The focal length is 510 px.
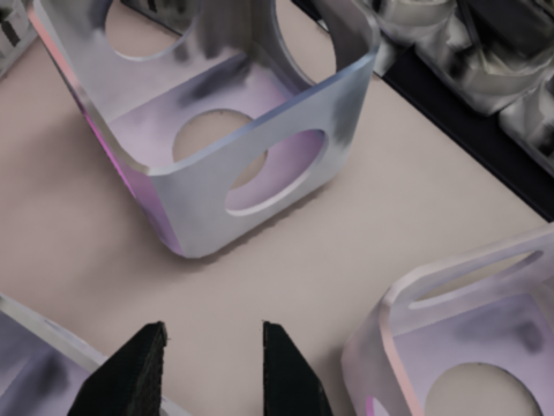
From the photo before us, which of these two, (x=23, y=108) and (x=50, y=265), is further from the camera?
(x=23, y=108)

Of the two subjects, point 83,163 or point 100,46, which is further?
point 83,163

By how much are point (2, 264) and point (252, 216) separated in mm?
99

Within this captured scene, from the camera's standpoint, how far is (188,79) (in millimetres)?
221

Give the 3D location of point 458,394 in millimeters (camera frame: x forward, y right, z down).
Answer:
(177, 62, 63)

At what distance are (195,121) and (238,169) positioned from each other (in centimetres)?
8.6

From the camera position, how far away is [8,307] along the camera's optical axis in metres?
0.109

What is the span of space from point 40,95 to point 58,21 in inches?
2.85

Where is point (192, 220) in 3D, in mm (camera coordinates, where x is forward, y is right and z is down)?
(152, -25, 4)

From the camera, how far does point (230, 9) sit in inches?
8.11

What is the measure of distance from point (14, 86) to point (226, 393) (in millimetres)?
163

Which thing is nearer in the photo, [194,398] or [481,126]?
[194,398]

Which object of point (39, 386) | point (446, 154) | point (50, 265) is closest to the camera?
point (39, 386)

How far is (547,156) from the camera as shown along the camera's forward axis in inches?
8.11

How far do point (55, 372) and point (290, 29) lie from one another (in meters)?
0.176

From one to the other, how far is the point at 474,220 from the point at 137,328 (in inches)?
5.30

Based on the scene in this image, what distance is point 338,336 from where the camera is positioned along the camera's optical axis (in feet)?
0.603

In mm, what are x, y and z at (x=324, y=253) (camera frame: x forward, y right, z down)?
(197, 18, 17)

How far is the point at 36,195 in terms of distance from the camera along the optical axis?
0.670ft

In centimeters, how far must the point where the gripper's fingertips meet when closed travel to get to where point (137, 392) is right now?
2.2

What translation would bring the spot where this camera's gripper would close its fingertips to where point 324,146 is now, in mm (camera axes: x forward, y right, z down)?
(76, 28, -42)

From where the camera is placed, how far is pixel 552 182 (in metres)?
0.208

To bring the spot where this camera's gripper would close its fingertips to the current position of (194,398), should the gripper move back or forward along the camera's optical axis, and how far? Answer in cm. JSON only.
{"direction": "forward", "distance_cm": 8.2}

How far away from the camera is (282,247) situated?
0.647 ft

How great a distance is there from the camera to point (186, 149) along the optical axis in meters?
0.214

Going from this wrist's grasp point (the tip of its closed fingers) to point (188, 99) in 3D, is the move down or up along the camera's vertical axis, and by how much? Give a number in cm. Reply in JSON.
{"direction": "up", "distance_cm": 6.8}

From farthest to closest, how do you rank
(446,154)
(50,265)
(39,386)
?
(446,154) > (50,265) > (39,386)
